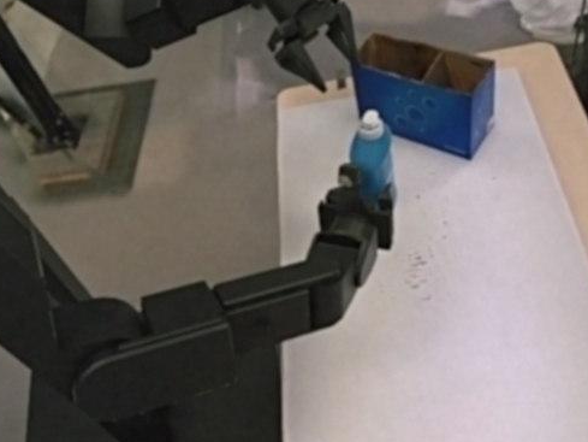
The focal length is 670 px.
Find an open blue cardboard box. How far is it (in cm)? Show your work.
Location: (405, 100)
Opposite edges: (352, 78), (494, 113)
Apparent size = sqrt((494 - 352)**2 + (113 - 78)**2) = 146 px
Physical size ~ 26.9 cm
Distance = focal length * physical size / apparent size = 670 * 26.9 / 146 = 123.4 cm
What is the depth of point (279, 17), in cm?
89.4
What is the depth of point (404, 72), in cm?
131.5
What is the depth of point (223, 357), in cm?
71.3
